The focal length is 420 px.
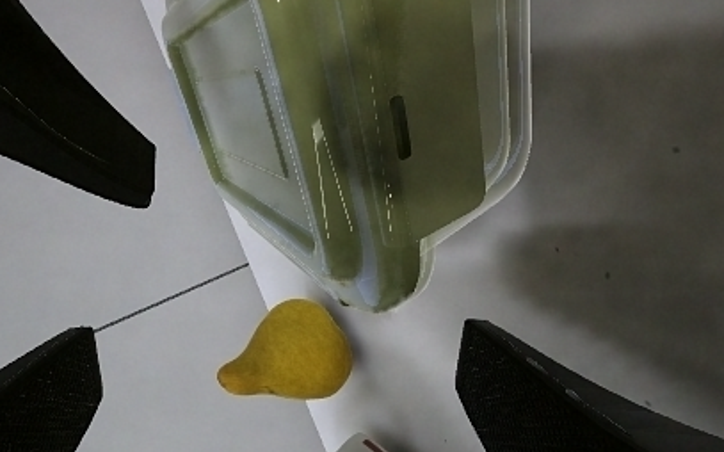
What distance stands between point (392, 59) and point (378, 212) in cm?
2.6

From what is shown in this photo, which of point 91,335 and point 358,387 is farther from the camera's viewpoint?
point 358,387

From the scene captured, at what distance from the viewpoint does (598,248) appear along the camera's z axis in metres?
0.114

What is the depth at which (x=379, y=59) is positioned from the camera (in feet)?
0.214

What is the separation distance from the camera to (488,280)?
0.153 meters

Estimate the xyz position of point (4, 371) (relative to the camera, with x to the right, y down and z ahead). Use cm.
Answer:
(-7.4, 3.0, 7.9)

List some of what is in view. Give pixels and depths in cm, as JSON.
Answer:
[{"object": "yellow pear", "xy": [299, 360], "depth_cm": 27.9}]

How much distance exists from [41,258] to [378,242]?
1.750 ft

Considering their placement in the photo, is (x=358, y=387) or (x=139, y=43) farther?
(x=139, y=43)

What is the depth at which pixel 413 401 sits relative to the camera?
25.1cm

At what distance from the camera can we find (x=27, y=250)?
447mm

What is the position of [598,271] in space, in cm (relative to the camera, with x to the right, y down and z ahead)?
(5.8, 1.1, 11.6)

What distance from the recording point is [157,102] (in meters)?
0.517

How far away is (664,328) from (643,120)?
0.159 ft

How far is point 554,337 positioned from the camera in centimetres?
13.8

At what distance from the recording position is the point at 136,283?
0.499 meters

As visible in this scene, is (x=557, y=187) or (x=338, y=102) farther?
(x=557, y=187)
